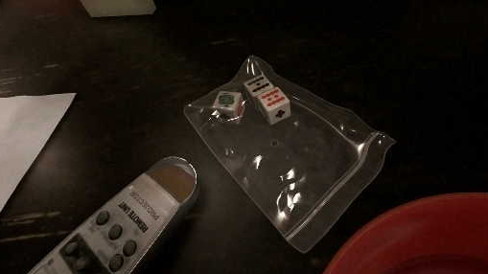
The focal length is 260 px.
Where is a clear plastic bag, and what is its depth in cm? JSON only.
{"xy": [261, 128], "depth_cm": 14.8}
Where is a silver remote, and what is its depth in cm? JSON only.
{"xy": [129, 232], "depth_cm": 12.6}
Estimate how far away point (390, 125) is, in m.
0.158
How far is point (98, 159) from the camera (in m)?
0.177
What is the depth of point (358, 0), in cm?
24.5
